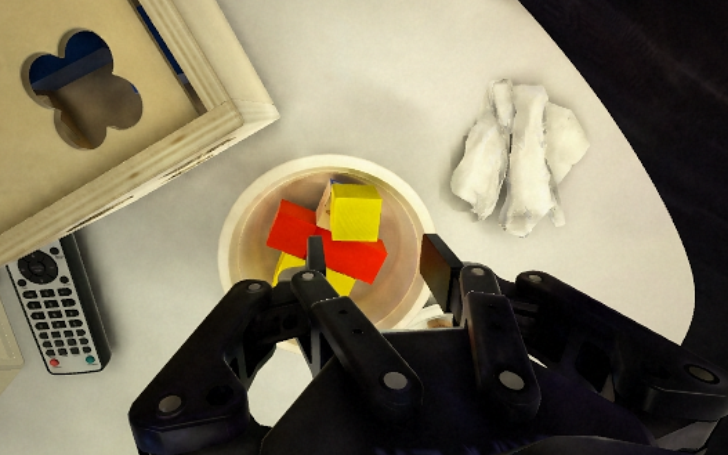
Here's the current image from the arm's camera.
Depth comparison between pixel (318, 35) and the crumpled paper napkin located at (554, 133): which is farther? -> the crumpled paper napkin located at (554, 133)
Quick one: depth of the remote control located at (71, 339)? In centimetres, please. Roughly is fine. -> 27 centimetres
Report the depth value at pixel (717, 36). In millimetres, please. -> 1061 millimetres
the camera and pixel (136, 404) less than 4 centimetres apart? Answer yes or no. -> no
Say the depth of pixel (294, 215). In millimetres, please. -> 254 millimetres
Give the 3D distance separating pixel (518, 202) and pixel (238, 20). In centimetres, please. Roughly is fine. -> 24 centimetres
